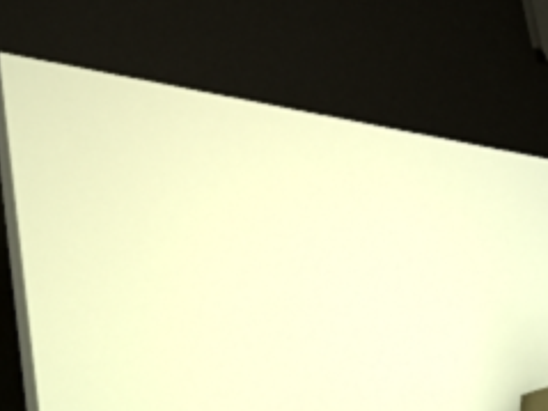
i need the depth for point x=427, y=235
About 2.22 m.

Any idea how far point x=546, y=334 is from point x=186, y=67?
They're about 1.09 m apart.

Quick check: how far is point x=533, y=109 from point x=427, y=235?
It comes to 1.80 m.

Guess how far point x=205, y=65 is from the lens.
It's 3.14 m away.

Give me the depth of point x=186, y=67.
Close to 3.10 m.

